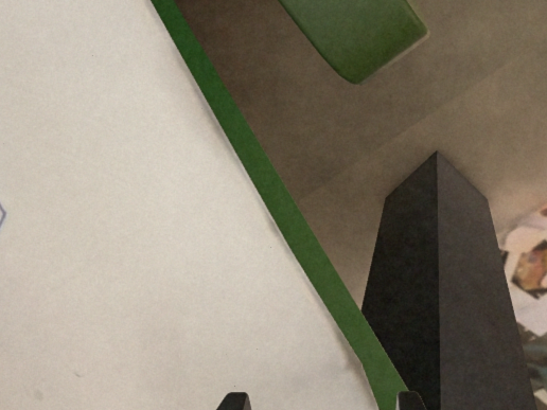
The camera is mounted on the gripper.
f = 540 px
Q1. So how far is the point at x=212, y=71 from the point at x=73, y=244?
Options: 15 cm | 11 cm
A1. 11 cm

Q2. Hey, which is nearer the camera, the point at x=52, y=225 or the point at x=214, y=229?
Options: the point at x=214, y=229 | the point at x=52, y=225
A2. the point at x=214, y=229

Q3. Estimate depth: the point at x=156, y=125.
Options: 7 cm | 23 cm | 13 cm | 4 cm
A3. 23 cm

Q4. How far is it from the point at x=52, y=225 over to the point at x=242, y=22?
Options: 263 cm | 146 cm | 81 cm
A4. 81 cm

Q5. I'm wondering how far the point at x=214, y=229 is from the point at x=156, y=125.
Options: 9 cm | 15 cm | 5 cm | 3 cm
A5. 5 cm

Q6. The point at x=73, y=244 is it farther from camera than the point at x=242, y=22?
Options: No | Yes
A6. No

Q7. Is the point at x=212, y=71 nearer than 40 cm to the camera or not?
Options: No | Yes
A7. Yes

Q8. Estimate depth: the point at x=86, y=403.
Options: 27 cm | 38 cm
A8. 27 cm

